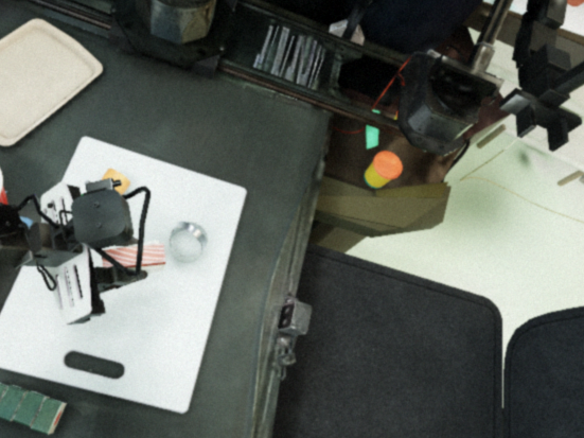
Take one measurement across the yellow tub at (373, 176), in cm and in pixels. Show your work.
Actual size ≈ 6.1 cm
Opposite edges: (374, 158), (389, 181)
Apparent size = √((389 − 374)² + (181 − 158)²) = 27 px
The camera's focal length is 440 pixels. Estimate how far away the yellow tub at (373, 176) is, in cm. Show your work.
Distance = focal length × actual size ÷ apparent size = 440 × 6.1 ÷ 27 = 99.4 cm
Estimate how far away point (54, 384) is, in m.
0.588
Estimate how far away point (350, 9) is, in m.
0.889
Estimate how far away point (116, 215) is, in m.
0.407
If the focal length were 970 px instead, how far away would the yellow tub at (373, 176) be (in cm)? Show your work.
Distance = focal length × actual size ÷ apparent size = 970 × 6.1 ÷ 27 = 219.1 cm
